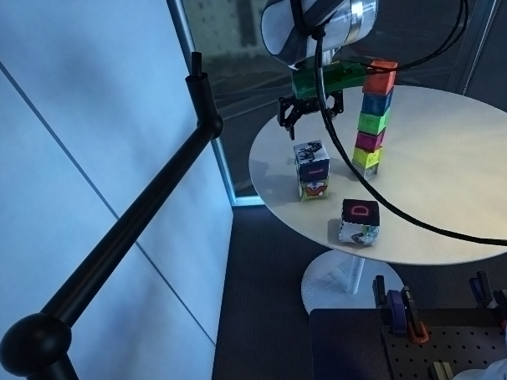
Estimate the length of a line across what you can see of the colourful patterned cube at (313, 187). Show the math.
Real size ≈ 8.0 cm
Edges: (298, 187), (327, 187)
Size in pixels = 327 − 298 = 29 px
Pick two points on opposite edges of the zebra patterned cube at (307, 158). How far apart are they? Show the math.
Real size ≈ 10.5 cm
Edges: (304, 143), (312, 181)
Size in pixels = √((312 − 304)² + (181 − 143)²) = 39 px
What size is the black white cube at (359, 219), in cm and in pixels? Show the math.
Real size ≈ 10.6 cm
Edges: (357, 243), (362, 200)
Size in pixels = √((362 − 357)² + (243 − 200)²) = 43 px
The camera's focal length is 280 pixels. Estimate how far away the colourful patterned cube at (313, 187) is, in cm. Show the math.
Distance = focal length × real size ÷ size in pixels = 280 × 8.0 ÷ 29 = 77.2 cm
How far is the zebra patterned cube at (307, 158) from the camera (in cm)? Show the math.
Distance = focal length × real size ÷ size in pixels = 280 × 10.5 ÷ 39 = 75.4 cm
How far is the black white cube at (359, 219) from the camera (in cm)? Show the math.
Distance = focal length × real size ÷ size in pixels = 280 × 10.6 ÷ 43 = 69.0 cm
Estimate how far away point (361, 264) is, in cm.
145.0
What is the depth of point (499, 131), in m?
0.917
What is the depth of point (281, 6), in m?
0.380
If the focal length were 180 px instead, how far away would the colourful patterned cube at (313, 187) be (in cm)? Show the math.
Distance = focal length × real size ÷ size in pixels = 180 × 8.0 ÷ 29 = 49.7 cm
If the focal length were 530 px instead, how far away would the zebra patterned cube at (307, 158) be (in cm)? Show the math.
Distance = focal length × real size ÷ size in pixels = 530 × 10.5 ÷ 39 = 142.7 cm
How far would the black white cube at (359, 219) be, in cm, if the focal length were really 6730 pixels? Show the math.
Distance = focal length × real size ÷ size in pixels = 6730 × 10.6 ÷ 43 = 1659.0 cm
